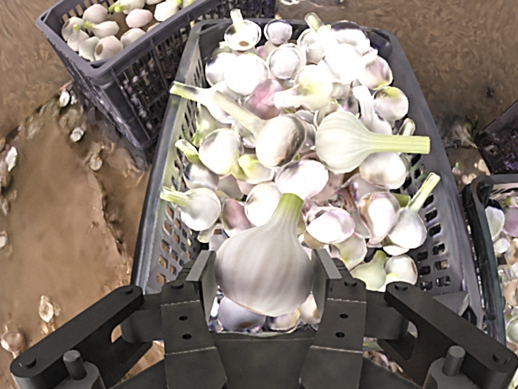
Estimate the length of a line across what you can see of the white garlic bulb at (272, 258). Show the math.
Actual size ≈ 4.1 cm
Edge pixels: (248, 229), (306, 299)
Size in pixels = sqrt((306 - 248)^2 + (299 - 229)^2) = 91 px
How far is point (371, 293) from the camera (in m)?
0.109
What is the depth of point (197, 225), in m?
0.304
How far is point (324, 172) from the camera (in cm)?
27.5
